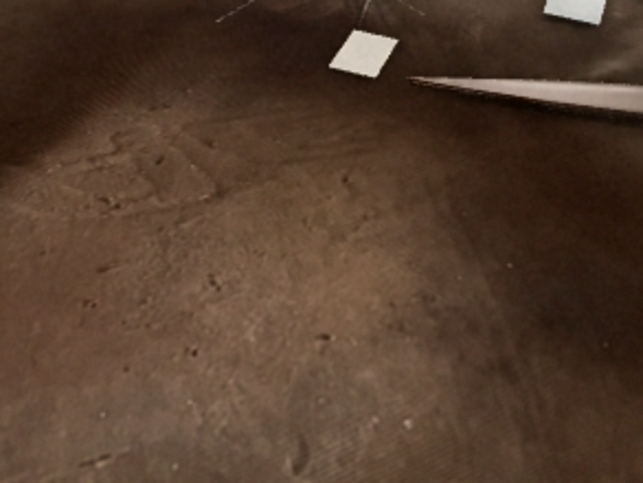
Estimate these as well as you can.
Which of the two, the spot at [290, 389] or the spot at [16, 207], is further from the camera? Answer: The spot at [16, 207]
What's the camera's distance to the spot at [5, 163]? In inches, please. Round it. Answer: 11 inches
Could you estimate how far the spot at [290, 387] is from the camera? In inches, please. Round it. Answer: 8 inches
Which is closer to the camera if you compare the spot at [382, 246] and the spot at [253, 429]? Answer: The spot at [253, 429]
Does the spot at [255, 53] fall at a range of less than 9.7 inches from the camera? (Y/N) Answer: N
Could you work out the distance between the spot at [16, 207] and the spot at [253, 429]? In inches, please. Round it. Answer: 5 inches
